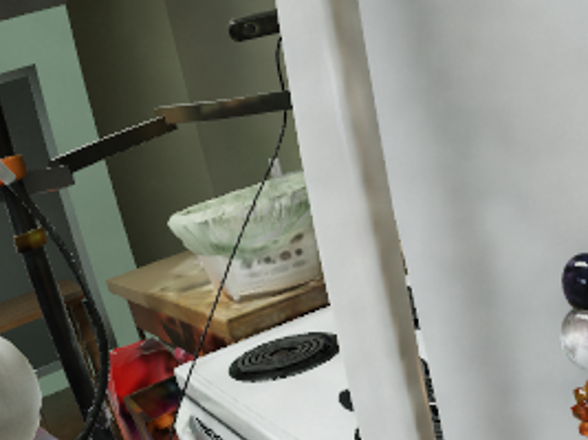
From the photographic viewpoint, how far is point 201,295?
5.685ft

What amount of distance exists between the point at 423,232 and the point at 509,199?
0.041 metres

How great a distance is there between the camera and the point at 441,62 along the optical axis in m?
0.180

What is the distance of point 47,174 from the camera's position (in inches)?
33.63

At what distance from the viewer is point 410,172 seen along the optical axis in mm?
206

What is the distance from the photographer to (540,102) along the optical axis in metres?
0.153

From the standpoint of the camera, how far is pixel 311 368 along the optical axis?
3.299 feet

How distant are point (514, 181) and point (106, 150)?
92.6 cm

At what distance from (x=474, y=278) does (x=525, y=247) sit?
2.5 cm

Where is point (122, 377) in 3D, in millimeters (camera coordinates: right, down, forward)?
(-413, 363, 1619)

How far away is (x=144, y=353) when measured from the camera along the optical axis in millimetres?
1687

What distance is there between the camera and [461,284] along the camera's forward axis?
0.649ft

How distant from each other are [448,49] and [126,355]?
5.355 ft

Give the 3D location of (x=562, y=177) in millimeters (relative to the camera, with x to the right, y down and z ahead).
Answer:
(60, -11, 153)

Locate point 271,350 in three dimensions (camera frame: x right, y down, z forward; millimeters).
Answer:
(-36, 206, 1103)

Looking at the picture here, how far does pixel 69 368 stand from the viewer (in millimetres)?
767
